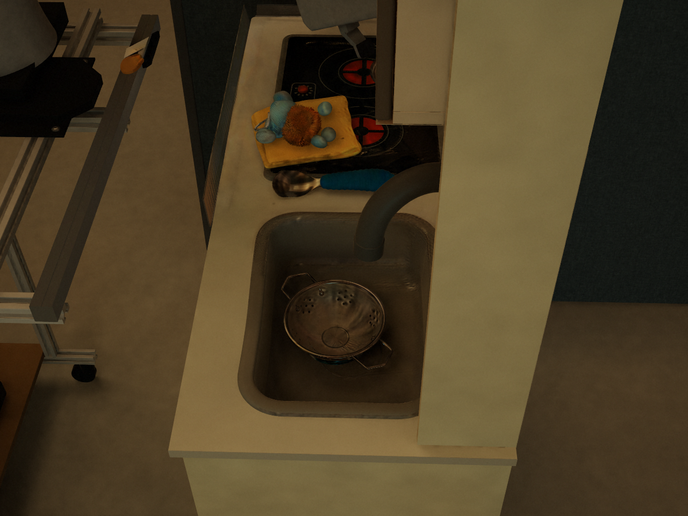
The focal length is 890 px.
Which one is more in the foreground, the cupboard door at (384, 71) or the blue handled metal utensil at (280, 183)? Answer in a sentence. The cupboard door is the nearer one.
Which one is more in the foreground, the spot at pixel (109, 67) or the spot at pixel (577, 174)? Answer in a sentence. The spot at pixel (577, 174) is the nearer one.
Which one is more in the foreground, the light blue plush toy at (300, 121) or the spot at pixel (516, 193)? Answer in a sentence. The spot at pixel (516, 193) is the nearer one.
